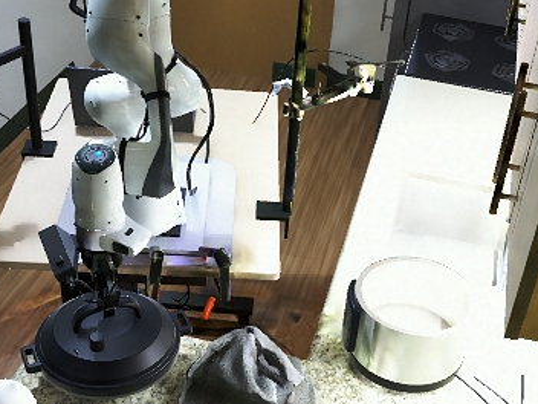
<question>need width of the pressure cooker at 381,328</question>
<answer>approx. 0.26 metres</answer>
